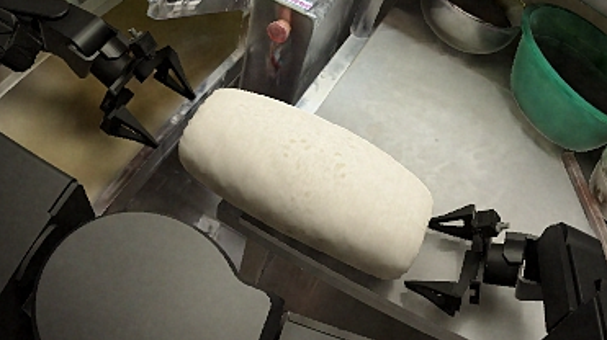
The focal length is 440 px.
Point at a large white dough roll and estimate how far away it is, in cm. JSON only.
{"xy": [239, 136], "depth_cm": 51.9}
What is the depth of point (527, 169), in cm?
78.0
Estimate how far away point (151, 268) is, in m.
0.216
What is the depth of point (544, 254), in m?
0.463
